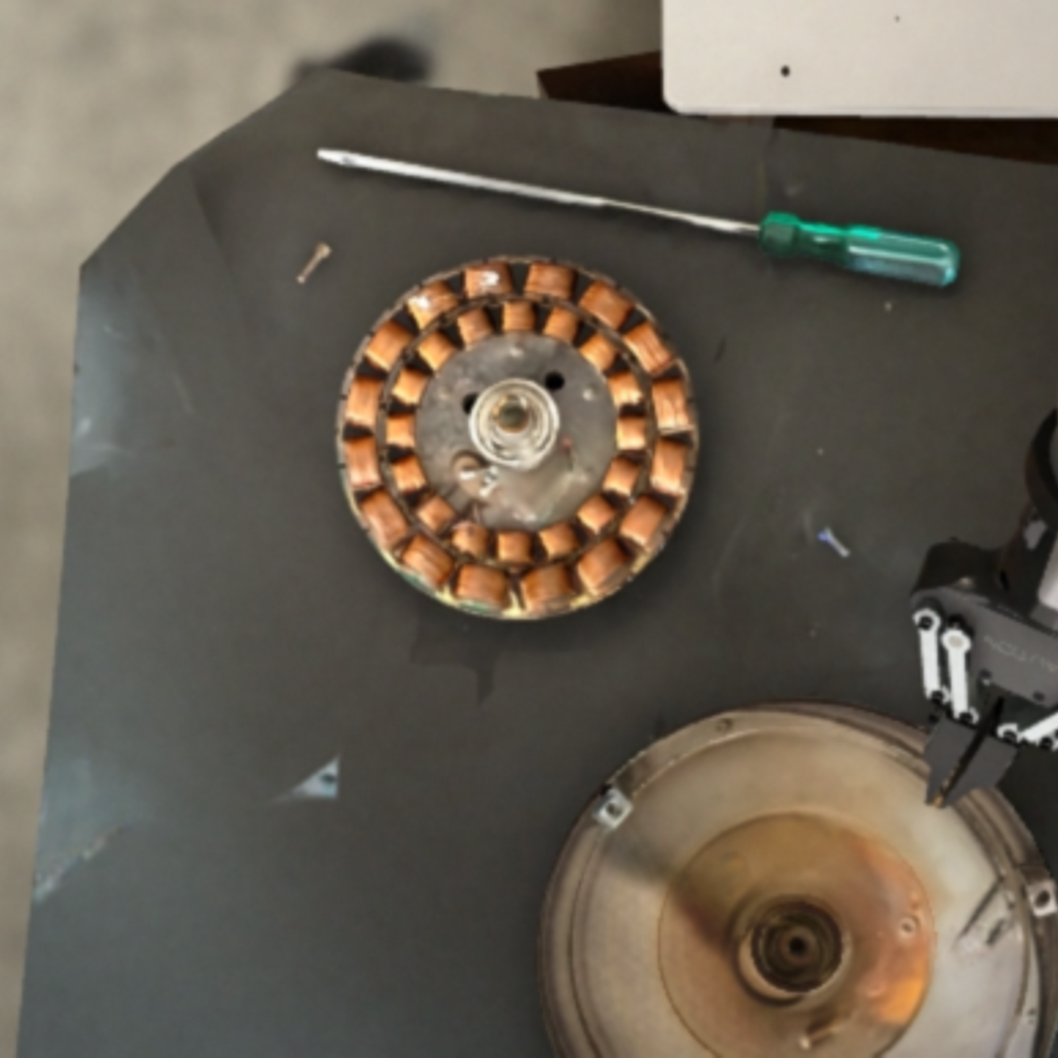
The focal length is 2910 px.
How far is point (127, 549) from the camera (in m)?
1.214
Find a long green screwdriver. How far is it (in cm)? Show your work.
Location: (916, 267)
Endpoints: (324, 150), (958, 266)
Apparent size = sqrt((958 - 324)**2 + (266 - 150)**2) = 645 px
Real size ~ 26.6 cm
Depth = focal length * real size / apparent size = 2910 * 26.6 / 645 = 120.0 cm
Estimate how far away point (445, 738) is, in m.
1.199
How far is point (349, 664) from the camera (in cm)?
120.4
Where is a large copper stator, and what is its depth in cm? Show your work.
Location: (513, 519)
Endpoints: (335, 437), (698, 437)
Apparent size = 698 - 335 = 363 px
Real size ~ 14.6 cm
Depth = focal length * real size / apparent size = 2910 * 14.6 / 363 = 117.0 cm
